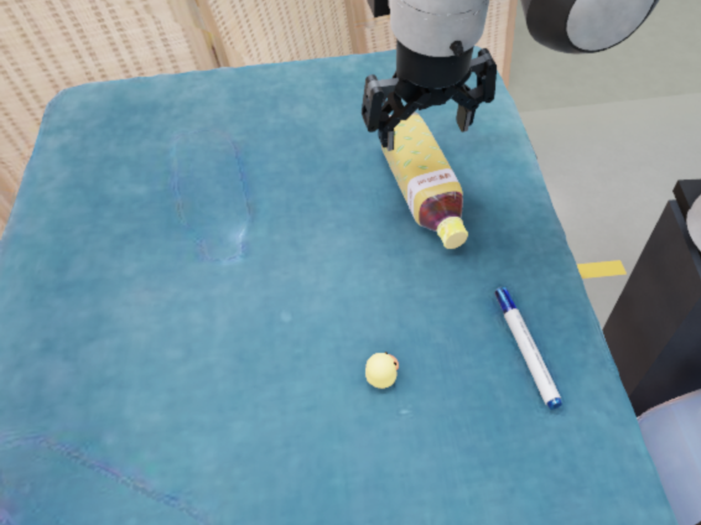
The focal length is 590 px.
Question: Not the length, the width: how wide is the yellow duck? Use inches. Return JSON.
Answer: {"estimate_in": 1.2}

Question: The white marker pen at (540, 377) or the yellow drink bottle at (425, 181): which one is farther away from the camera? Return JSON.
Answer: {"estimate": "yellow drink bottle"}

